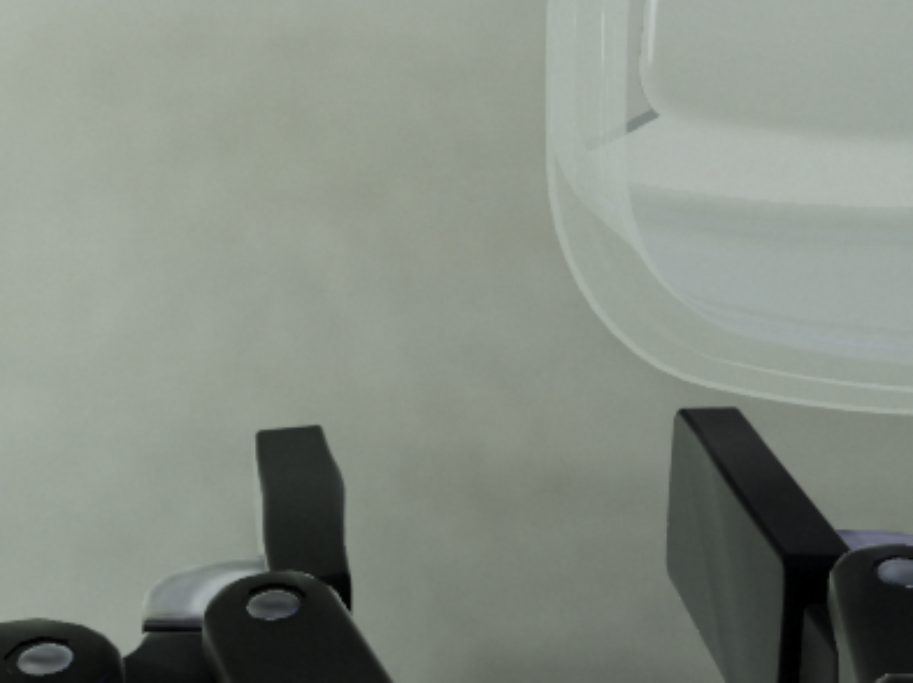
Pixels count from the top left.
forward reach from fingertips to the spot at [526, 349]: 5 inches
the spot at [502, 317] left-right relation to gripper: right
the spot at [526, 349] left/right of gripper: right
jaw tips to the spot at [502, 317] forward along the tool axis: 5 inches
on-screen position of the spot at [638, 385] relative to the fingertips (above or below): above
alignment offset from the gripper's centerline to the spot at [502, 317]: 1 inch to the right, then 1 inch down
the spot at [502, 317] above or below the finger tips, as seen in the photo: above
